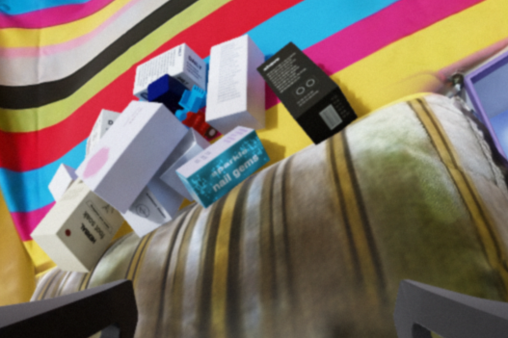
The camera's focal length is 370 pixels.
Input: How far must the end effector move forward until its tips are level with the black box at (311, 99)?
1. 9.5 cm 2. 16.7 cm
Output: 2. 16.7 cm
Input: How much lateral travel brings the tool tip in line with the teal box at (219, 178)?
1. 3.6 cm to the right 2. 3.6 cm to the left
Output: 2. 3.6 cm to the left
Input: Operator question: is the white box at (136, 153) on the right of the gripper?
1. Yes 2. No
Output: 2. No
Input: Of pixel (142, 173) and pixel (274, 213), which do my fingertips lie closer to?
1. pixel (142, 173) 2. pixel (274, 213)
Output: 2. pixel (274, 213)
Input: I'm trying to aim at the black box at (311, 99) — tell me the sideways and up/down shift.
1. 3.2 cm to the right, then 4.8 cm down 2. 3.2 cm to the left, then 4.8 cm up 3. 3.2 cm to the right, then 4.8 cm up 4. 3.2 cm to the left, then 4.8 cm down
Output: 3. 3.2 cm to the right, then 4.8 cm up
Input: How far ahead, along the approach direction, is the white box at (136, 153) from the gripper fingers?
1. 10.5 cm 2. 17.5 cm
Output: 2. 17.5 cm
